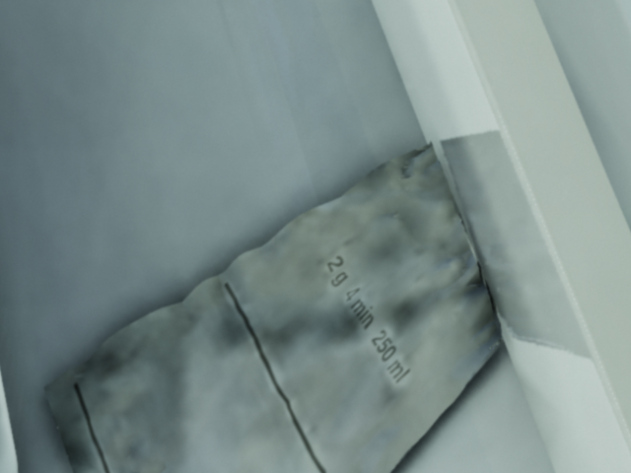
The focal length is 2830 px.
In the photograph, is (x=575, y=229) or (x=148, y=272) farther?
(x=148, y=272)

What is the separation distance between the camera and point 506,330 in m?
0.795

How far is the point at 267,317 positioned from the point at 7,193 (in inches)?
3.58

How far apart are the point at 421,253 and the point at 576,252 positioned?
11.0 centimetres

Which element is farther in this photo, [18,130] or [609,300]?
[18,130]

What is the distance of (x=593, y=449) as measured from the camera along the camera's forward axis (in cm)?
72.1

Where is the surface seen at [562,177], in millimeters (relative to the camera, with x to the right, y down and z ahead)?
(62, -15, 710)

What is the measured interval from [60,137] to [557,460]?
0.180m

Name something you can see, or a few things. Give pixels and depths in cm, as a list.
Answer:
- wrapper (407, 323): 79.6 cm

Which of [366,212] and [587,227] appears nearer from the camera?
[587,227]

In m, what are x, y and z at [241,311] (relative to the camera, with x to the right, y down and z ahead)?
(-0.021, 0.021, 0.799)

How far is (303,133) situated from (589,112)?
0.480 feet

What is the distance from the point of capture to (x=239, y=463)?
77.9 cm

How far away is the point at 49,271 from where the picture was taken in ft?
2.683

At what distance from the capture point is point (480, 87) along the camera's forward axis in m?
0.727

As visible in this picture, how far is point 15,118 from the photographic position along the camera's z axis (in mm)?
842

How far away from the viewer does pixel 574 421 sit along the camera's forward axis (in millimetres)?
735

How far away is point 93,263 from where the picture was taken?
0.819 metres
